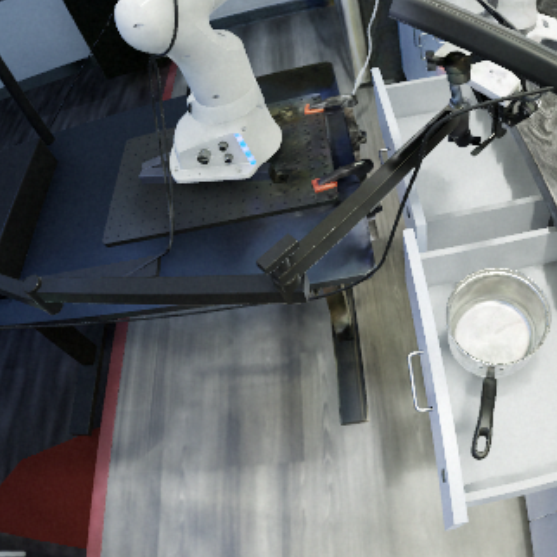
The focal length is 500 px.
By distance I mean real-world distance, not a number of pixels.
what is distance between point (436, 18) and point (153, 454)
1578 millimetres

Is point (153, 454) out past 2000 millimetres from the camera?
no

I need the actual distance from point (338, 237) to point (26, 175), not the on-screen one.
883 millimetres

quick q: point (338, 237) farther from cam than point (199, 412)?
no

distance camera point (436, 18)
350 millimetres

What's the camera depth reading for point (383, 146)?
2092 millimetres

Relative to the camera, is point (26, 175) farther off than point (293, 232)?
yes

